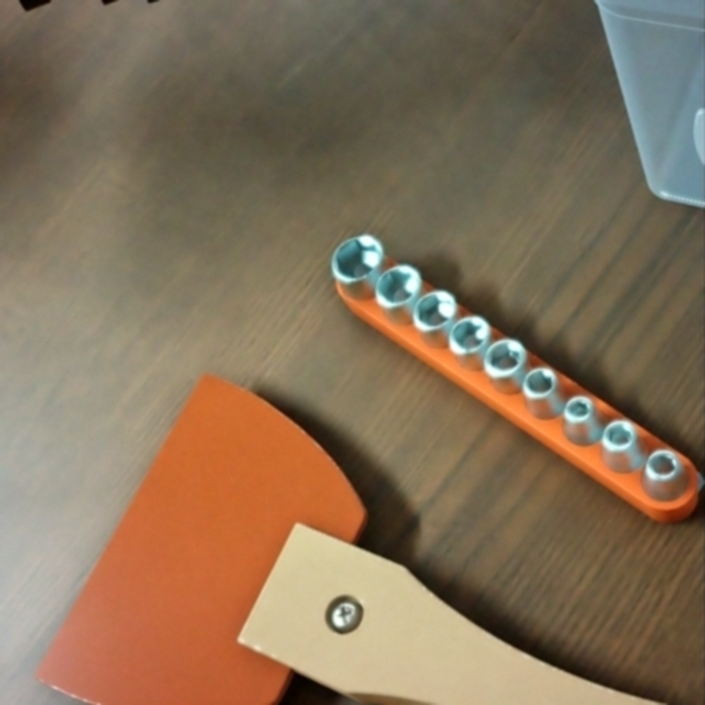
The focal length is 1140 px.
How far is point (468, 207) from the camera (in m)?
0.355
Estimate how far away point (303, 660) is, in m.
0.283
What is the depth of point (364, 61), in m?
0.398
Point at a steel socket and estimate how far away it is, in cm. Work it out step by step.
Position in the image: (672, 474)
Endpoints: (641, 476), (689, 476)
Apparent size = 689 − 641 = 48 px
True size ≈ 1.1 cm
Depth = focal length × true size / apparent size = 1140 × 1.1 / 48 = 26.1 cm
